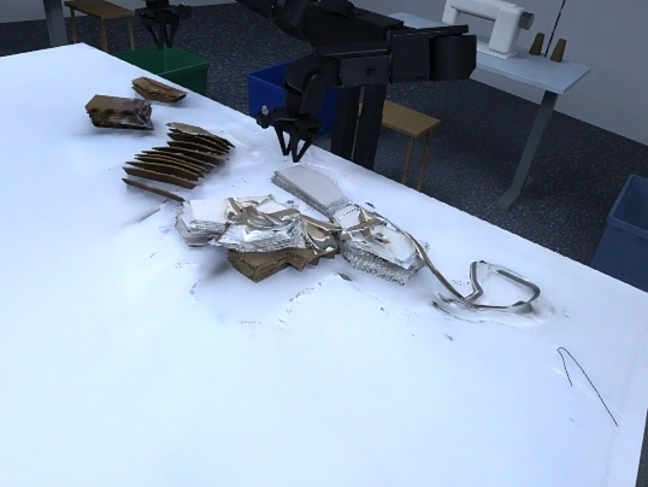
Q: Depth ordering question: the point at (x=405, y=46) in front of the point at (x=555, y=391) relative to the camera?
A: no
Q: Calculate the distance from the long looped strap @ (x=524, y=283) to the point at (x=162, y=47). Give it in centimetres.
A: 106.5
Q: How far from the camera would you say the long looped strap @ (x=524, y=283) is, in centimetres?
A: 97.8
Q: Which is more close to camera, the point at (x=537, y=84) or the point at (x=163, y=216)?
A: point at (x=163, y=216)
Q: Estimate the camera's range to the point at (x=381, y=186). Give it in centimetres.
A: 122.4
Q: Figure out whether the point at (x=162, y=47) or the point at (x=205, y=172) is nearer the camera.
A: point at (x=205, y=172)
